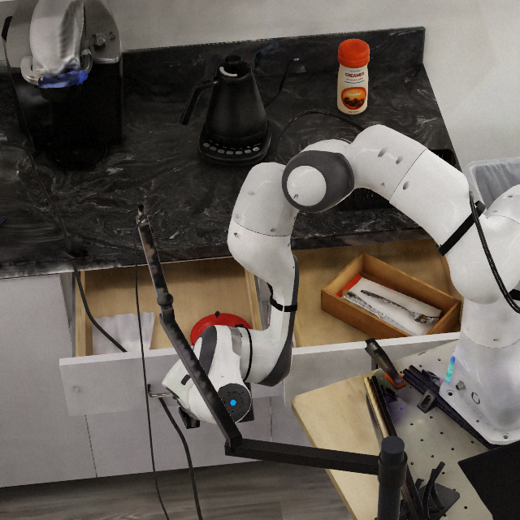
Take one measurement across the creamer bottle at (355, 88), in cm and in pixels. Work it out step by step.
True span ≈ 7.2 cm
Edge pixels: (337, 88), (368, 88)
Span in pixels = 368 − 337 = 31 px
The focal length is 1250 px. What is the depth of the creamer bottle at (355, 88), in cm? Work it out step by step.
Depth = focal length × true span ÷ span in pixels = 1250 × 7.2 ÷ 31 = 290.3 cm
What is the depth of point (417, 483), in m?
2.145
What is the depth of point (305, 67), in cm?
311.8
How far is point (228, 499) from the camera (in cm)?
323.8
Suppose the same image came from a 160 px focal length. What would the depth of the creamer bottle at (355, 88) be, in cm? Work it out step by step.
Depth = focal length × true span ÷ span in pixels = 160 × 7.2 ÷ 31 = 37.2 cm
